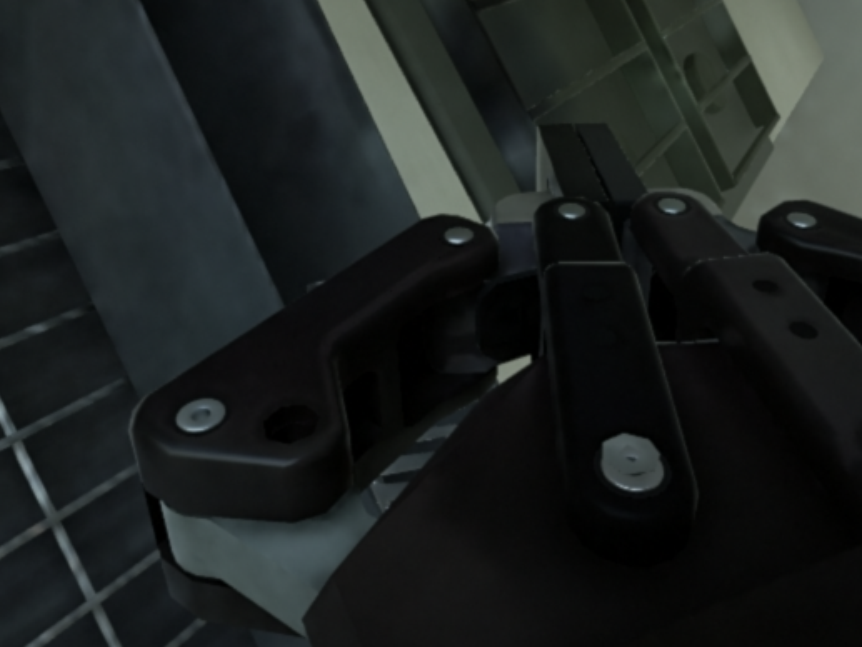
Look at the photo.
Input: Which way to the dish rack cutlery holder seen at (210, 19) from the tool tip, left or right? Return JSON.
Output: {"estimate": "left"}
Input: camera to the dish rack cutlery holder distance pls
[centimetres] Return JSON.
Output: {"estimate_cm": 33.7}
